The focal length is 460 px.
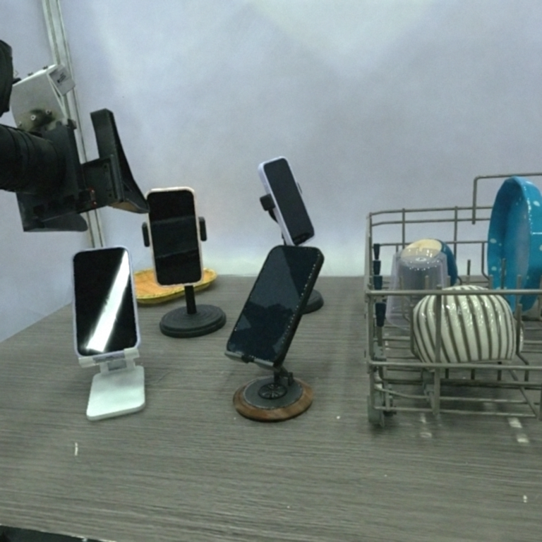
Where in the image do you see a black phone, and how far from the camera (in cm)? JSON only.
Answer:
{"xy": [271, 335], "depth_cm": 50.5}

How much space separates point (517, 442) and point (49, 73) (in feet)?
1.93

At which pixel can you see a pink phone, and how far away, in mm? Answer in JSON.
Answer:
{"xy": [183, 233], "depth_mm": 699}

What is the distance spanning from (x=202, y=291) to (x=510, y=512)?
70.4cm

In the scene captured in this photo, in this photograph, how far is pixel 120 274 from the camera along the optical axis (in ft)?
1.97

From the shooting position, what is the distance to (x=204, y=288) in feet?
3.22

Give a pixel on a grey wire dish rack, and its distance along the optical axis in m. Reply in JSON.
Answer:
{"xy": [374, 401], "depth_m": 0.468}

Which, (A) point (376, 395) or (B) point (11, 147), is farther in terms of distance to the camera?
(A) point (376, 395)

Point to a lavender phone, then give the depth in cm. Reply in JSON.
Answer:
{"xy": [103, 276], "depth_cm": 59.6}

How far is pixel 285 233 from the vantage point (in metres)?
0.76

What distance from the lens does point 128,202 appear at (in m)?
0.48

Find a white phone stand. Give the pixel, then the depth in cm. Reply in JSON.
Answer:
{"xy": [113, 384], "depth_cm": 59.6}

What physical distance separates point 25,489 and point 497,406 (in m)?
0.49

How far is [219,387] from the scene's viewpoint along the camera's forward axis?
1.919 ft

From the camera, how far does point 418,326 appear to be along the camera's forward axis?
1.539 feet

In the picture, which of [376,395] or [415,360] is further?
[415,360]

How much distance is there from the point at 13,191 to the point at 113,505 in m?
0.30

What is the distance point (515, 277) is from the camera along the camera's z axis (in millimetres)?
668

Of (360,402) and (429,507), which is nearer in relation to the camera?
(429,507)

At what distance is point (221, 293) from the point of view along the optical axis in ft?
3.08

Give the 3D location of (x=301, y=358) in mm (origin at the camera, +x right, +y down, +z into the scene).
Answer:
(43, 122, 643)

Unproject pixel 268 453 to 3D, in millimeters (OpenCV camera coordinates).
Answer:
(-2, 181, 457)
